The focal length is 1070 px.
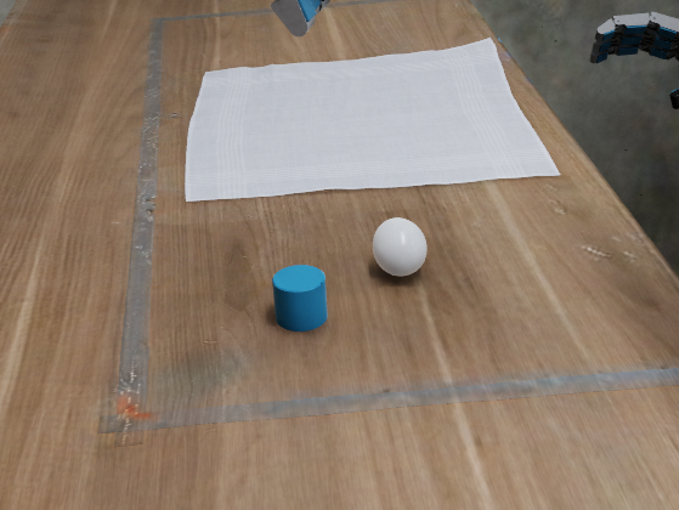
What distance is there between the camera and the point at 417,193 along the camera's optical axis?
3.550 ft

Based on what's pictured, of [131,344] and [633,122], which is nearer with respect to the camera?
[131,344]

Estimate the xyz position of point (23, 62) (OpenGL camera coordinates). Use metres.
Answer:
(-0.450, 0.275, -1.517)

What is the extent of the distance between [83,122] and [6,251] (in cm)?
32.9

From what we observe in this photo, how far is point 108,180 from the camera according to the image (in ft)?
3.76

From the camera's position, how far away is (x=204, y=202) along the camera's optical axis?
3.571 ft

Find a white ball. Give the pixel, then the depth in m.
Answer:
(390, 242), 0.913 m

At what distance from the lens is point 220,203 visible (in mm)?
1084

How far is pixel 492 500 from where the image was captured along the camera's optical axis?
2.251ft

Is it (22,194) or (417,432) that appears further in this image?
(22,194)

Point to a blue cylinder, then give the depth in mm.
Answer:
[292, 282], 861 mm

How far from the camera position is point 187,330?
877 mm

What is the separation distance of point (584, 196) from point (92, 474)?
0.57 m

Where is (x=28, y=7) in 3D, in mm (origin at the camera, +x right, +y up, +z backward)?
(-517, 411, -1769)

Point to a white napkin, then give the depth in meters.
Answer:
(290,119), 1.270 meters

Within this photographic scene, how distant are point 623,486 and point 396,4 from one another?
1117 millimetres

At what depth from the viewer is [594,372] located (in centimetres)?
80.3

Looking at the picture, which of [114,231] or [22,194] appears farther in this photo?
[22,194]

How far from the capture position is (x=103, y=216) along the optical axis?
3.511 ft

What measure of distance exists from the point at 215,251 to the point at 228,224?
0.06 m
